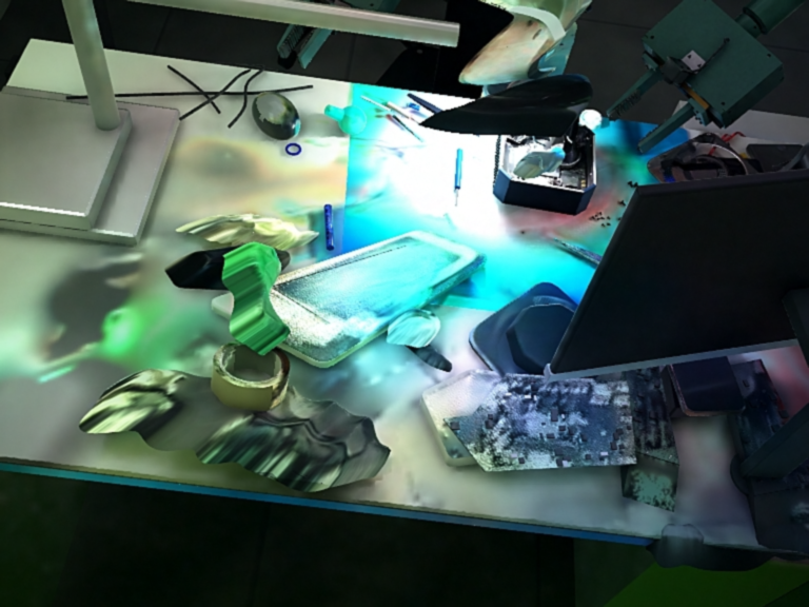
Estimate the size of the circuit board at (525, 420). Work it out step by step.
True size ≈ 20.2 cm
Edge pixels: (447, 425), (632, 415)
Size in pixels = sqrt((632 - 447)^2 + (425 - 415)^2) = 185 px
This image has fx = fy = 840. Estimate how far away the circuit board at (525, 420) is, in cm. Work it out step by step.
Depth = focal length * true size / size in pixels = 840 * 20.2 / 185 = 91.7 cm
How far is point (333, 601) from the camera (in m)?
1.542
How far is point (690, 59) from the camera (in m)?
1.013
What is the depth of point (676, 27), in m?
1.031
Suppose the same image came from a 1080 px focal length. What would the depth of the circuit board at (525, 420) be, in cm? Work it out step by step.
Depth = focal length * true size / size in pixels = 1080 * 20.2 / 185 = 117.9 cm
